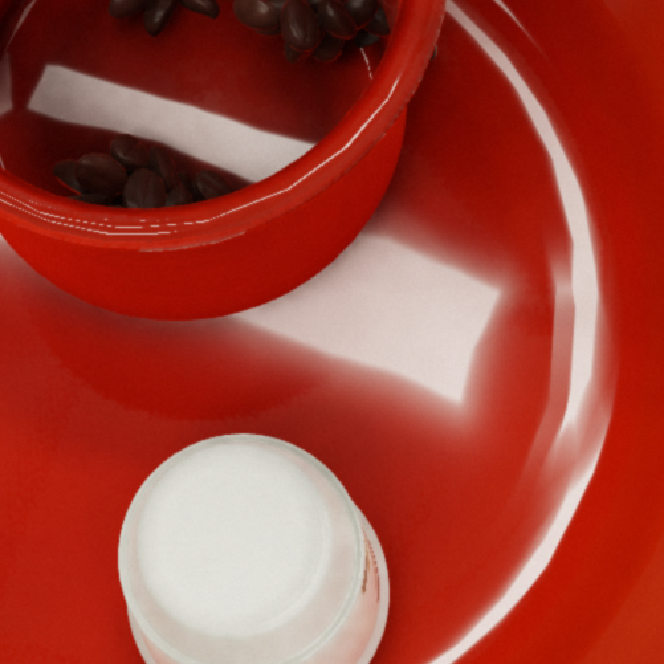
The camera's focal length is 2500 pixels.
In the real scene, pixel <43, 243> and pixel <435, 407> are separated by three inches, point to point.
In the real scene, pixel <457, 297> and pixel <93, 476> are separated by three inches, point to point.
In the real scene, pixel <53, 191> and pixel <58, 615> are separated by three inches, point to point.
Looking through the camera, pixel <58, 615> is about seventeen inches away.
